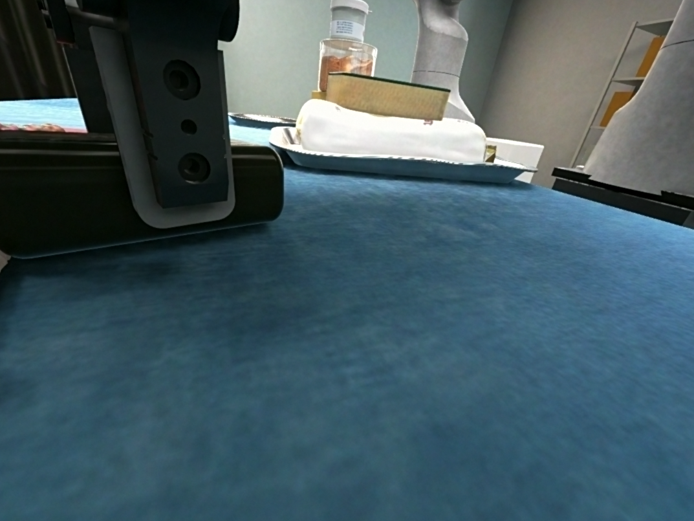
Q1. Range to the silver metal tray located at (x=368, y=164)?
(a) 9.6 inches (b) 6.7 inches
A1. (a) 9.6 inches

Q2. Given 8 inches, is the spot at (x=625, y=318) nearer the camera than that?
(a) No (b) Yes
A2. (b) Yes

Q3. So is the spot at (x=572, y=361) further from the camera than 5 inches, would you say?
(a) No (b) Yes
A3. (a) No

